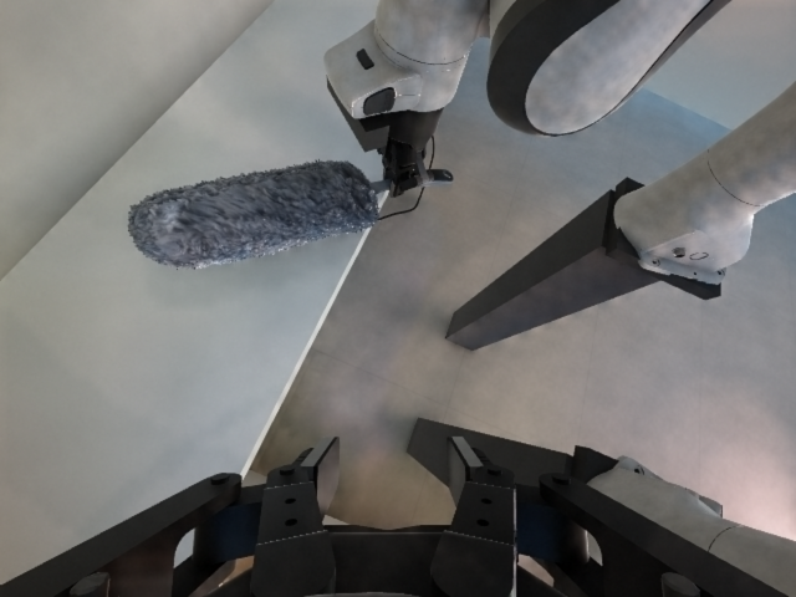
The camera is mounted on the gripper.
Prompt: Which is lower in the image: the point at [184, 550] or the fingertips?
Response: The point at [184, 550]

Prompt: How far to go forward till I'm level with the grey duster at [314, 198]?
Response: Roughly 22.0 centimetres

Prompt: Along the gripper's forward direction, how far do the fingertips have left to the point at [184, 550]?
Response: Roughly 24.2 centimetres

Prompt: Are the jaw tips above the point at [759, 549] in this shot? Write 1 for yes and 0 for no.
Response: 1

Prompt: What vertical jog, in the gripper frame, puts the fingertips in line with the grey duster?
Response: Up 23.4 centimetres

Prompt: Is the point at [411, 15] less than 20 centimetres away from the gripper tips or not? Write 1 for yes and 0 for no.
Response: 0

